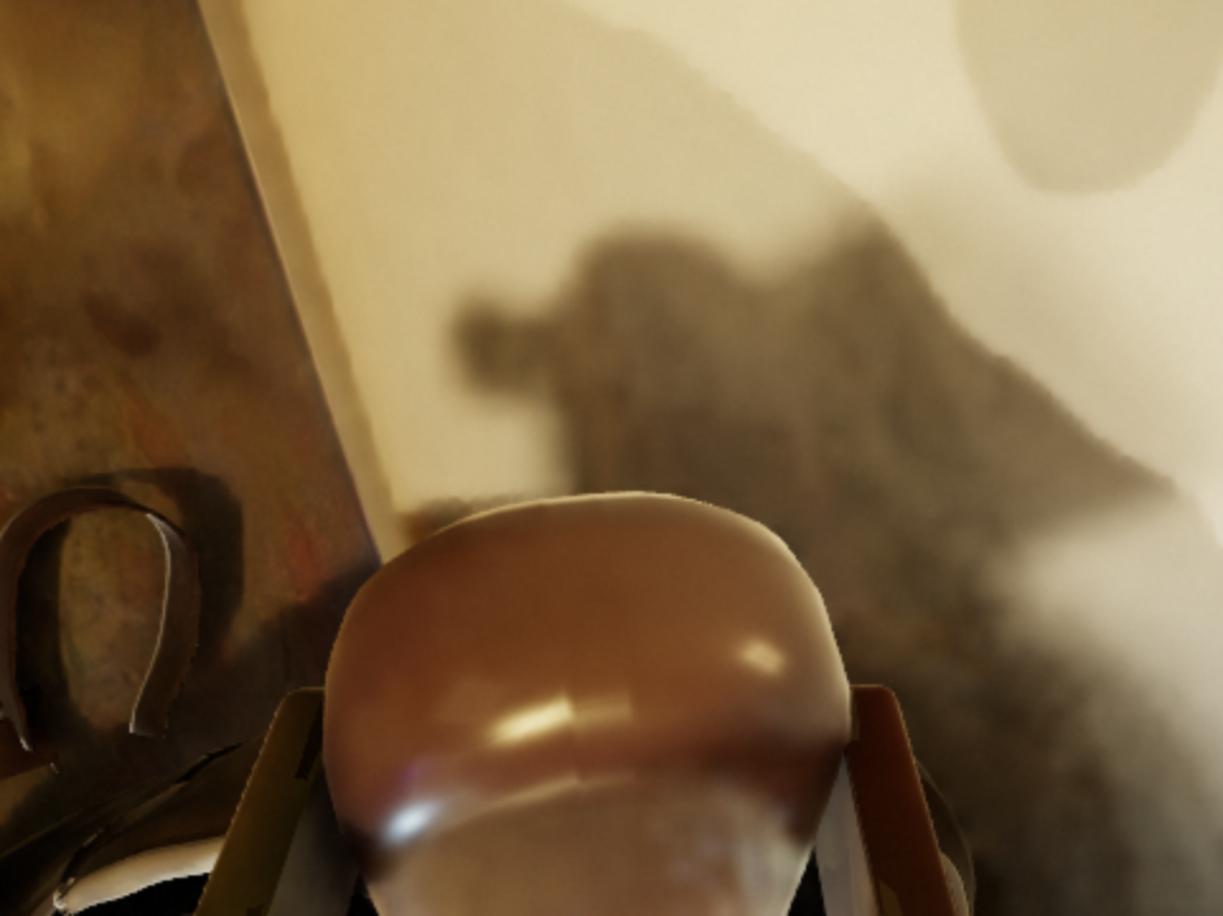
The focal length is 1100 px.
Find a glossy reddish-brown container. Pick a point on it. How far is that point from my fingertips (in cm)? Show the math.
Where the fingertips would meet: at (587, 743), depth ≈ 11.6 cm
Glossy reddish-brown container: at (535, 764), depth ≈ 8.6 cm
Ahead = object depth − fingertip depth = 8.6 − 11.6 = -3.0 cm
Right of the fingertips ≈ -0.3 cm
Down from the fingertips ≈ -0.7 cm
Straight-line distance = √(ahead² + right² + down²) = √((-3.0)² + (-0.3)² + (-0.7)²) = 3.1 cm
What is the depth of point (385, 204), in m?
0.37
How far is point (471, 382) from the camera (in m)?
0.38
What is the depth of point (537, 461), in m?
0.38
